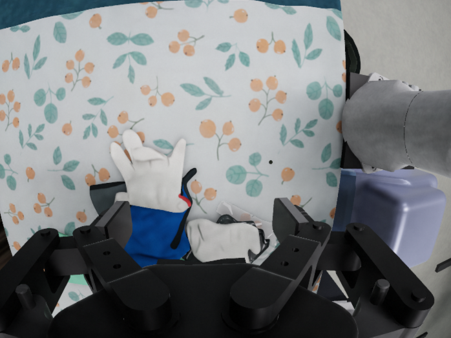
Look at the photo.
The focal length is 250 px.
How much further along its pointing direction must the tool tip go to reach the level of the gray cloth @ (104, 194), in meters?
The fingertips would draw level with the gray cloth @ (104, 194) after a forward move of 0.24 m.
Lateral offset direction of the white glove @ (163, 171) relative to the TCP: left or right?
In the photo, the white glove @ (163, 171) is found to the left of the gripper.
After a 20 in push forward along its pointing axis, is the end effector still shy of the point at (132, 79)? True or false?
False.
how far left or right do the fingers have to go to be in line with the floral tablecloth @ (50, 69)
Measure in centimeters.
Lining my fingers up with the floral tablecloth @ (50, 69) takes a sideways move of 27 cm left.
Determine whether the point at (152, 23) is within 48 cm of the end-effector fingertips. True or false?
True.
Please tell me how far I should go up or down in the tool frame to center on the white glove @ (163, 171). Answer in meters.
For the arm to point straight at the white glove @ (163, 171), its up/down shift in the gripper's own frame is 0.04 m down.
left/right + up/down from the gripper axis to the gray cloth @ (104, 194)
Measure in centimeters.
To center the gray cloth @ (104, 194) on the tool axis, the gripper moves 17 cm left and 8 cm down.
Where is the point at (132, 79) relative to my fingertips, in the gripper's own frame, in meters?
In the end effector's own frame, reaching the point at (132, 79) takes a move of 0.11 m left, 0.11 m up and 0.25 m forward.
